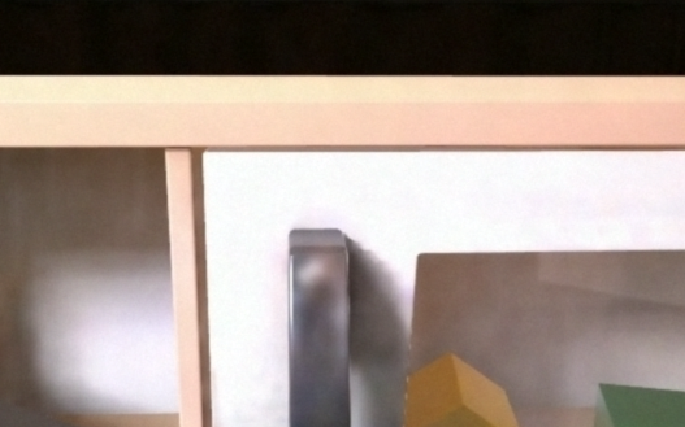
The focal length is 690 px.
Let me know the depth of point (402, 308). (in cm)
16.4
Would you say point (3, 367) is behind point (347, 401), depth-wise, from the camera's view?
Yes
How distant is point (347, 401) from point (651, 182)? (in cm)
8.6
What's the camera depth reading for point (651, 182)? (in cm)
16.1
